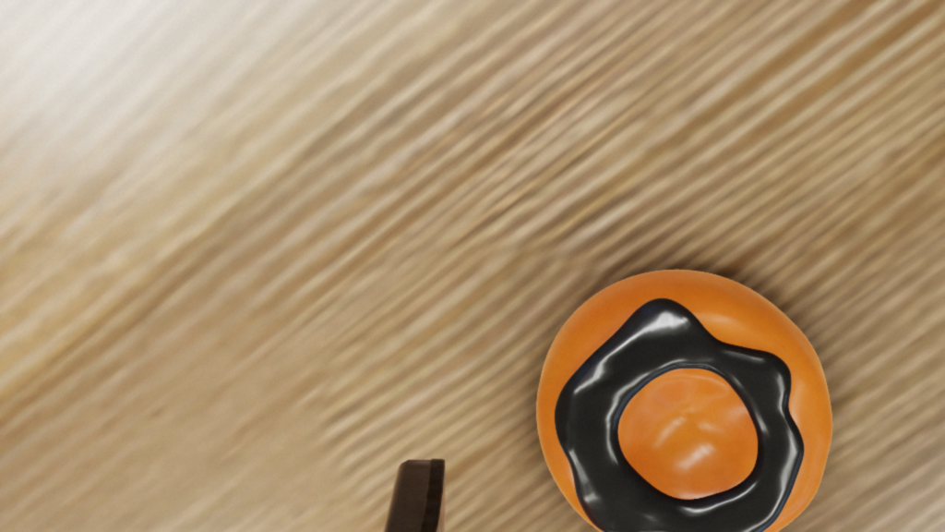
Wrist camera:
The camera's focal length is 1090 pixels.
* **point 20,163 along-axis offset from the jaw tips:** 8 cm
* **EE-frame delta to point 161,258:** Left 11 cm, then up 1 cm, then forward 8 cm
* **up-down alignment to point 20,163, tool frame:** Up 4 cm
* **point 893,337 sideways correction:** Right 5 cm
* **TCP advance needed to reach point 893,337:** 7 cm
